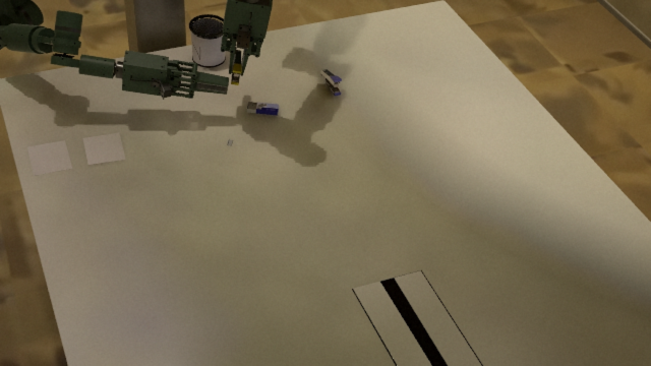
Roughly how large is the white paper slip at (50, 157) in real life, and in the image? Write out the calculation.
True span ≈ 7.8 cm
Opposite edges: (30, 161), (67, 154)
Span in pixels = √((67 − 30)² + (161 − 154)²) = 38 px
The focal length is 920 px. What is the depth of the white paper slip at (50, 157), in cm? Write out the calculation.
Distance = focal length × true span ÷ span in pixels = 920 × 7.8 ÷ 38 = 188.8 cm
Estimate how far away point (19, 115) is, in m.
2.070
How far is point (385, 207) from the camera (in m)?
1.922
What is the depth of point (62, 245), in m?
1.788
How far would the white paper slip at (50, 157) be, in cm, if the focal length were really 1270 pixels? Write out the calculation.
Distance = focal length × true span ÷ span in pixels = 1270 × 7.8 ÷ 38 = 260.7 cm
